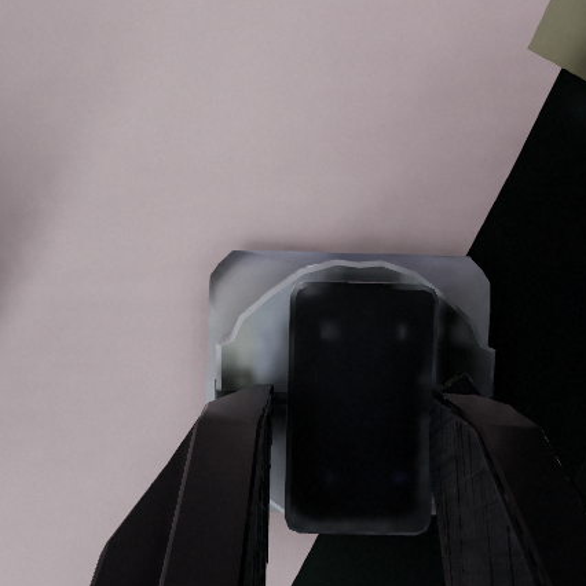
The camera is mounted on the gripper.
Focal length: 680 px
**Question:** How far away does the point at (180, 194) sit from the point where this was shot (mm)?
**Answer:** 127 millimetres

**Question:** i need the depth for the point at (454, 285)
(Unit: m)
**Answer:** 0.123 metres

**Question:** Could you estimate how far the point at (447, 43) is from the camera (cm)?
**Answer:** 12.6 centimetres

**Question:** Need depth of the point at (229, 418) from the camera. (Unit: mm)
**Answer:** 78 millimetres

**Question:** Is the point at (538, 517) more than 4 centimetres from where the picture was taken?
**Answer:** Yep

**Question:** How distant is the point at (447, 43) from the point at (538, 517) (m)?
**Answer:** 0.093 metres

